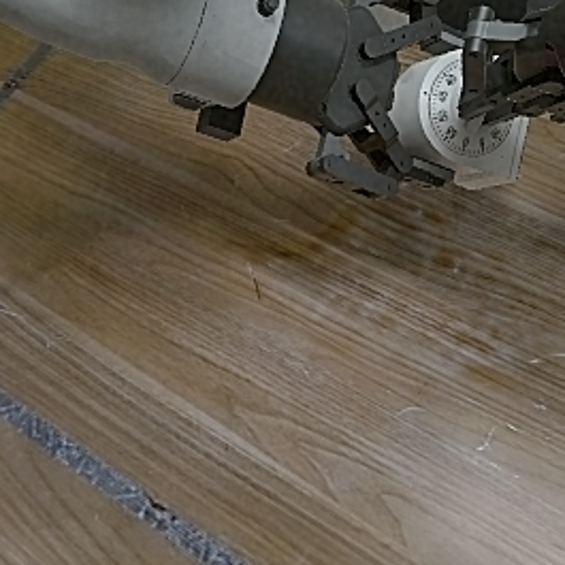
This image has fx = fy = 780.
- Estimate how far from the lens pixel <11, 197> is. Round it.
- approx. 75 centimetres
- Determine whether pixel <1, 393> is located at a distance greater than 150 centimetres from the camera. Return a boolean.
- false
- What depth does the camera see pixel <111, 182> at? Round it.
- approx. 73 centimetres
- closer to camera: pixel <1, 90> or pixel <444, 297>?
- pixel <444, 297>
